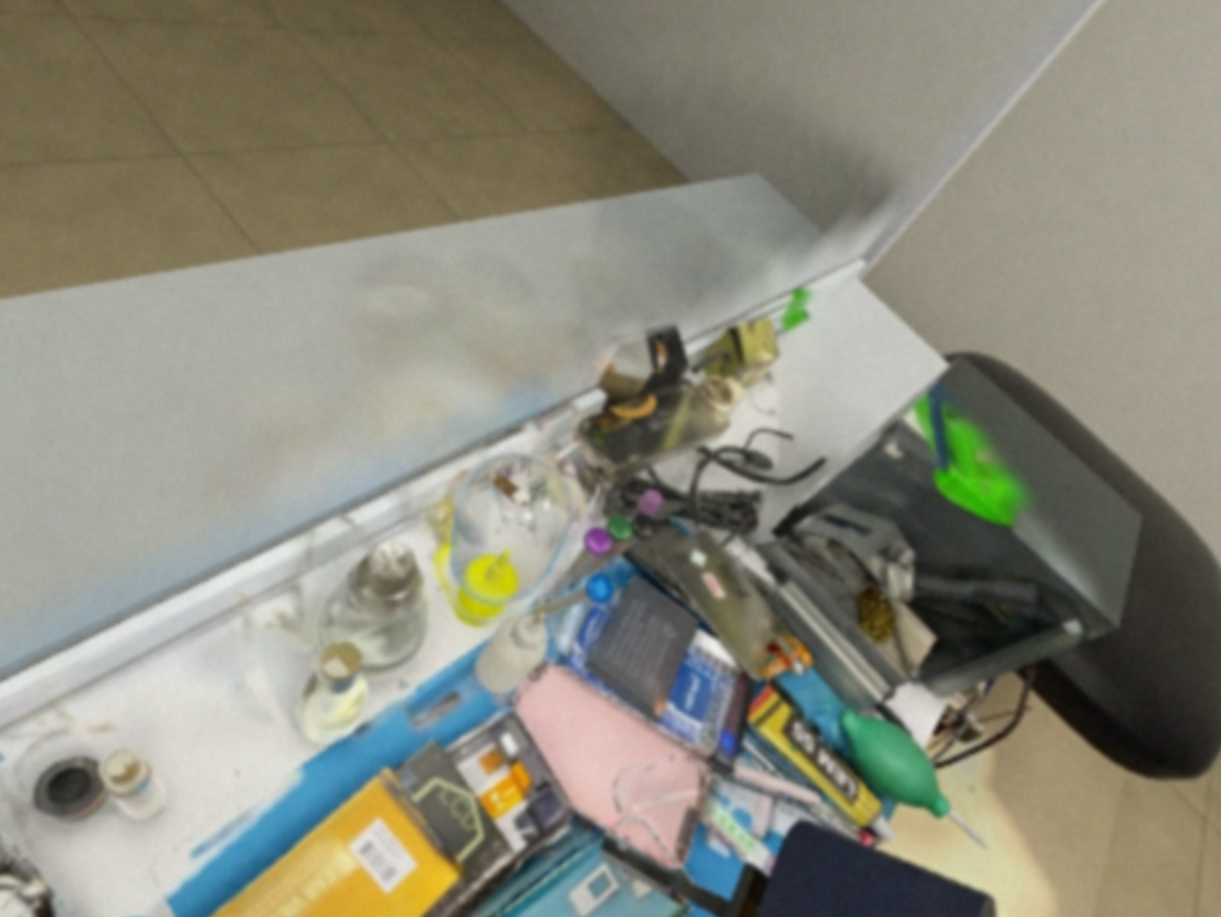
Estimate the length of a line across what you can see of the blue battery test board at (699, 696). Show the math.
Actual span: about 6.5 cm
Endpoints: (674, 684), (746, 720)
Span in the image = sqrt((746 - 674)^2 + (720 - 684)^2) = 80 px
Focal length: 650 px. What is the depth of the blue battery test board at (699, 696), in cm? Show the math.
Depth = focal length * actual span / span in the image = 650 * 6.5 / 80 = 52.8 cm
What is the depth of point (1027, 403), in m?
1.488
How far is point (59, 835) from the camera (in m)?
0.336
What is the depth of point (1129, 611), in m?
1.168
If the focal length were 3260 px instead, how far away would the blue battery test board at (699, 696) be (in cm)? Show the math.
Depth = focal length * actual span / span in the image = 3260 * 6.5 / 80 = 264.9 cm
